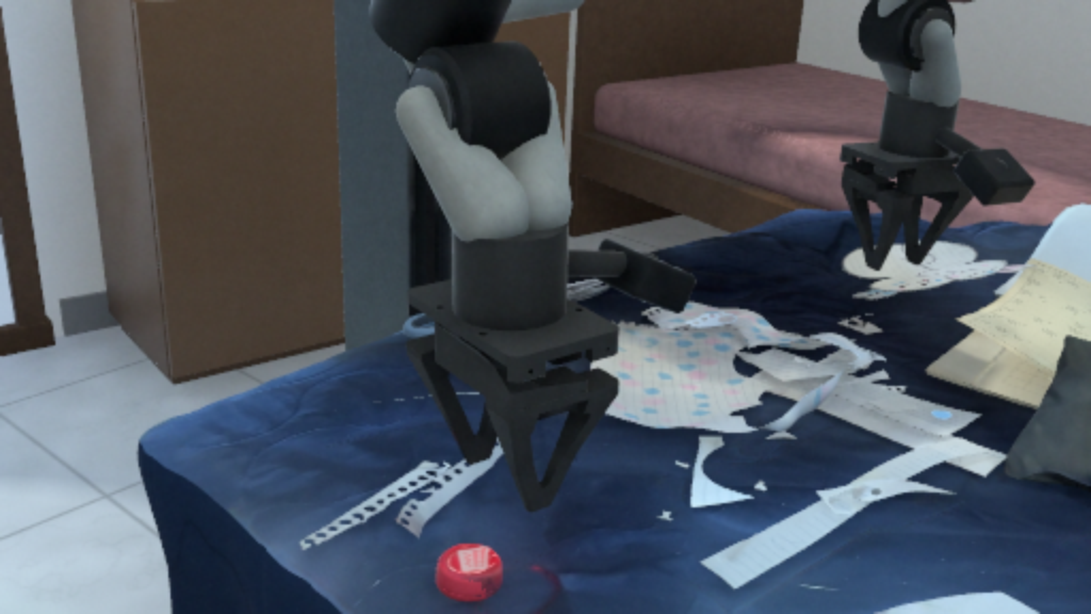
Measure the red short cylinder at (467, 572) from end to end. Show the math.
Physical size: about 3.5 cm
Edges: (437, 572), (502, 572)
Apparent size = 502 - 437 = 65 px
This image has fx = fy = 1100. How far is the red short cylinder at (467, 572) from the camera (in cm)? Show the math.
Depth = focal length * physical size / apparent size = 1100 * 3.5 / 65 = 59.2 cm
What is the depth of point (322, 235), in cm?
235.3
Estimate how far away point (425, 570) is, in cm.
61.8
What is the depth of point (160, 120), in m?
2.063
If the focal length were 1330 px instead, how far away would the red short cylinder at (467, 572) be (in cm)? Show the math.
Depth = focal length * physical size / apparent size = 1330 * 3.5 / 65 = 71.6 cm
